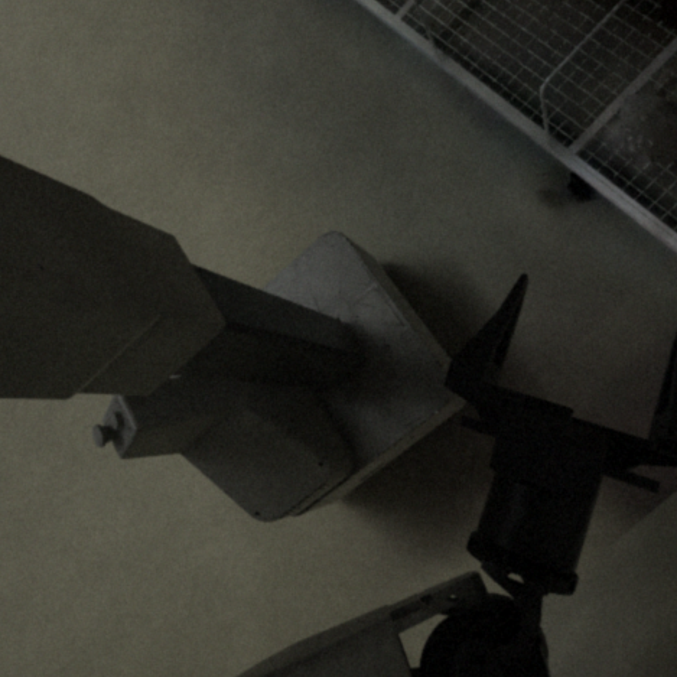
### Find the depth of the spot at pixel (100, 565).
1.74m

### Straight-line distance, the spot at pixel (137, 195) to the spot at pixel (13, 321)?
1.54m

### How far does the spot at pixel (234, 568) lie from the point of view of this shot?
1.54m

### Distance of the spot at pixel (221, 188) from the lens?
1.73m

### how far away is the spot at pixel (119, 261) from the spot at pixel (221, 188)
1.23m

